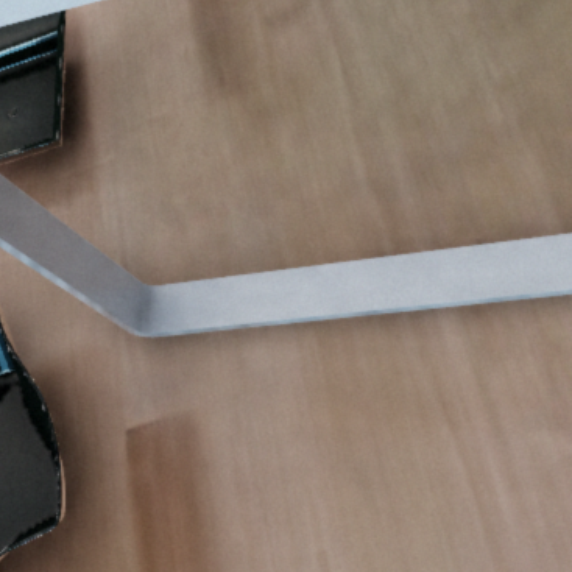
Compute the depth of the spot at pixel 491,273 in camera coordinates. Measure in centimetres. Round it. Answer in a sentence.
I'd estimate 24cm.

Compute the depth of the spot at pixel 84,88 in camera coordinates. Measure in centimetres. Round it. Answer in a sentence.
I'd estimate 33cm.

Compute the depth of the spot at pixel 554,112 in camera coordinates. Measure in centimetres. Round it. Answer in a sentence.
I'd estimate 26cm.

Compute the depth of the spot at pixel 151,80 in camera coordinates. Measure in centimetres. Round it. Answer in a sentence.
I'd estimate 32cm.

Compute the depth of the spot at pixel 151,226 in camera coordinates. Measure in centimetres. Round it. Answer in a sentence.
I'd estimate 29cm.

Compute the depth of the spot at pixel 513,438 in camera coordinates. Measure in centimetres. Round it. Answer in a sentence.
I'd estimate 23cm.

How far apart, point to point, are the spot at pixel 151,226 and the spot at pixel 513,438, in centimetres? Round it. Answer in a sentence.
That's roughly 13cm.

